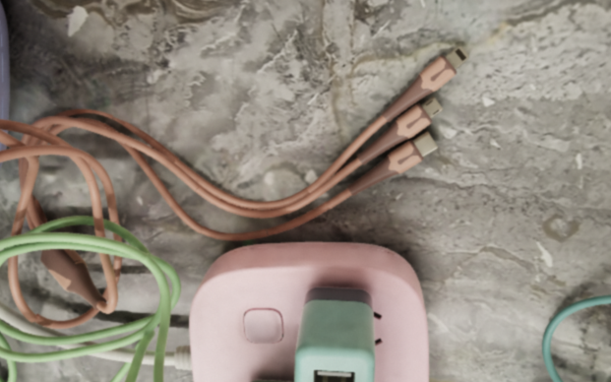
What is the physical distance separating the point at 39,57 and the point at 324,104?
0.393ft

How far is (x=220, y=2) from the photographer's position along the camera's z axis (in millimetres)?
235

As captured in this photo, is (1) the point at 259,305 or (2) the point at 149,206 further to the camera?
(2) the point at 149,206

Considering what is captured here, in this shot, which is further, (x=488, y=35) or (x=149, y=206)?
(x=149, y=206)

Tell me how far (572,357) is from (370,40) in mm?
166

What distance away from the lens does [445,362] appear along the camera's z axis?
272mm

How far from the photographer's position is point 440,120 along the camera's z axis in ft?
0.789

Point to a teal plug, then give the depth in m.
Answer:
[331,354], 0.188 m

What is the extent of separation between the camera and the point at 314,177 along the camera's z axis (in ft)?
0.826

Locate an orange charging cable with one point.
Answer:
[42,132]

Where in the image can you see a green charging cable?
(135, 251)

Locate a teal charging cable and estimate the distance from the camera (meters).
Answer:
[553,373], 0.259 meters

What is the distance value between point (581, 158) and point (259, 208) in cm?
13.4

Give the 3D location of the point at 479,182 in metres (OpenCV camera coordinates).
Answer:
(0.072, -0.003, 0.246)

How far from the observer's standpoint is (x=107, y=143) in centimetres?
25.5

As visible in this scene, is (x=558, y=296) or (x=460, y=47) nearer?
(x=460, y=47)

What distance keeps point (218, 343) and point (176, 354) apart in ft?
0.086

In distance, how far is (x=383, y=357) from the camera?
24.0 centimetres

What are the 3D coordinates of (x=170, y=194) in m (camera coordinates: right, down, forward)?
(-0.058, 0.001, 0.258)

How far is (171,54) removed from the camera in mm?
242

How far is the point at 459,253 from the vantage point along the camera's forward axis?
256 millimetres
